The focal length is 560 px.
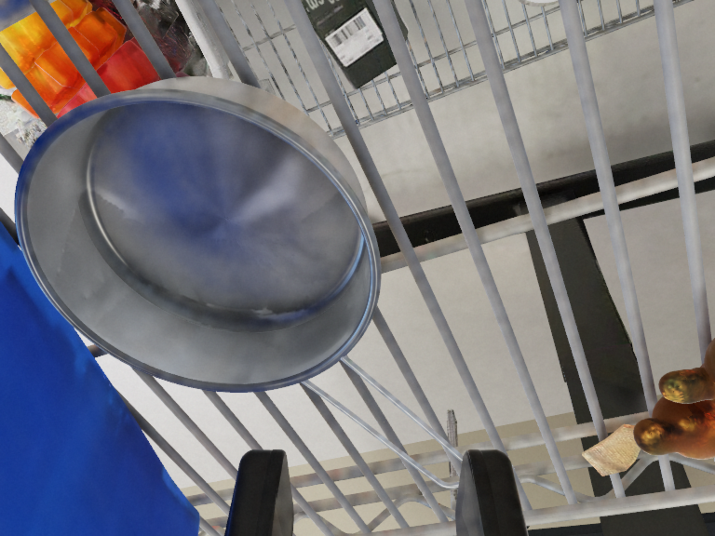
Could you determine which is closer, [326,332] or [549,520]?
[326,332]

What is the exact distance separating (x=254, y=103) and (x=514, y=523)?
10.4cm

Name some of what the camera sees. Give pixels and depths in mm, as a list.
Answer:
- silver pan (226, 262): 183 mm
- brown toy (683, 414): 179 mm

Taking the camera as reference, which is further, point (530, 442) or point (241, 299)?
point (530, 442)

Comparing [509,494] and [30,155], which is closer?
[509,494]

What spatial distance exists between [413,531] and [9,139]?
673 mm

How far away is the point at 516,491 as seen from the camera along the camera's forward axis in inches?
3.48

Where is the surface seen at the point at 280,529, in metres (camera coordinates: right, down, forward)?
(-0.012, 0.043, 0.092)

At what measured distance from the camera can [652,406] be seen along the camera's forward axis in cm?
20.8

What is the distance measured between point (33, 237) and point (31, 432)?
65 mm

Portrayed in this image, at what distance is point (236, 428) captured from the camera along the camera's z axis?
9.37 inches

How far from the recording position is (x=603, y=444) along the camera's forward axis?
215 mm

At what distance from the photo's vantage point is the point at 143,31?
0.144 meters

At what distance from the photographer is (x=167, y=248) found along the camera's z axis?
0.182 m

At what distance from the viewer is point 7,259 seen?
0.179m

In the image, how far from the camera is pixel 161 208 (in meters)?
0.173

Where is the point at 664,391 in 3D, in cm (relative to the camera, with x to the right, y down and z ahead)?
(9.5, 3.8, 17.5)

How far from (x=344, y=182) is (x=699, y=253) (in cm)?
11.2
